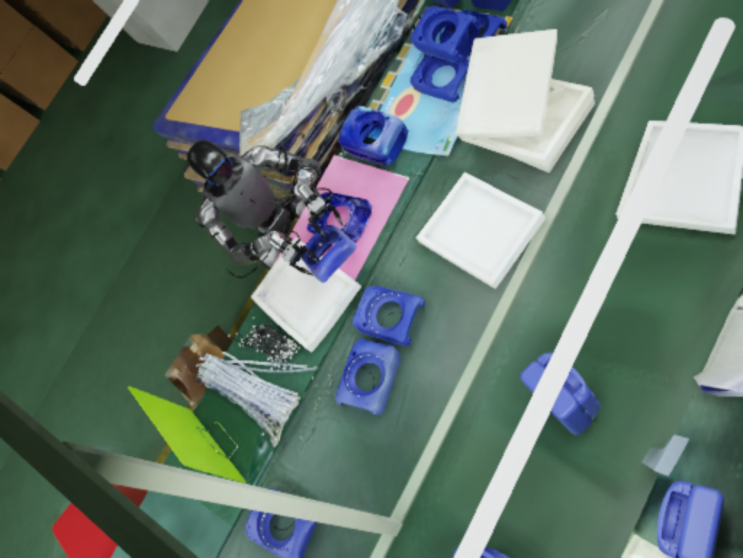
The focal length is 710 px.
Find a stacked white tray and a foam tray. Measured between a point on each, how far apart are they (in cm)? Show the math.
Stacked white tray: at (497, 99), depth ≈ 233.3 cm
Foam tray: at (460, 230), depth ≈ 240.0 cm
Offset in the image plane ≈ 43.7 cm
Depth offset = 240.0 - 233.3 = 6.7 cm
Straight-line distance = √(offset in the image plane² + depth offset²) = √(43.7² + 6.7²) = 44.2 cm
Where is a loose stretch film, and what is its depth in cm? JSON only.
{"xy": [346, 60], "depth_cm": 274.9}
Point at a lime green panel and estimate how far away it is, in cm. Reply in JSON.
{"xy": [200, 448], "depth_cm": 236.6}
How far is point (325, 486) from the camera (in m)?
2.294
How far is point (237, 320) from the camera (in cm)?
365.4
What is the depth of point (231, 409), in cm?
255.4
